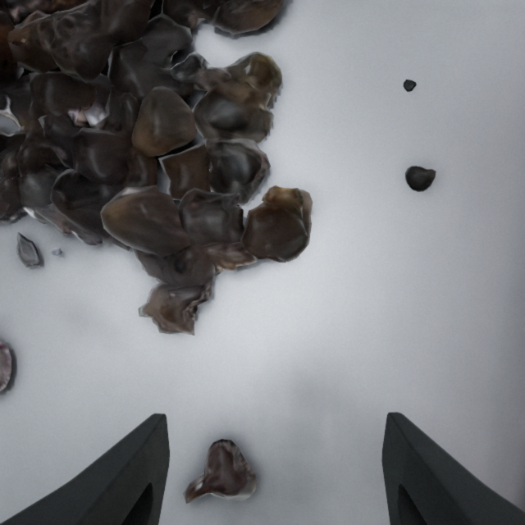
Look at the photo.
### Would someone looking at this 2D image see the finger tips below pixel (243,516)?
No.

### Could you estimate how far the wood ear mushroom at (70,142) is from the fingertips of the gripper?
About 19.0 cm.

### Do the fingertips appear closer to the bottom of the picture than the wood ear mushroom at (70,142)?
Yes.

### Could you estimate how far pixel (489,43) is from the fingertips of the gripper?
About 25.0 cm.

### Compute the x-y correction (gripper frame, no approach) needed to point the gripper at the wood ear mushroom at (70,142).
10.5 cm left and 4.0 cm up.

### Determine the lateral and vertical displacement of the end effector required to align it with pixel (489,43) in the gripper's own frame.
11.2 cm right and 8.5 cm up.

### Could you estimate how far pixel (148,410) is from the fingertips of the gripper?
About 15.1 cm.

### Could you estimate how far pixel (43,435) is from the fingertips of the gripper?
About 18.2 cm.

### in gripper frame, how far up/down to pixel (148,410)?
8.6 cm down.

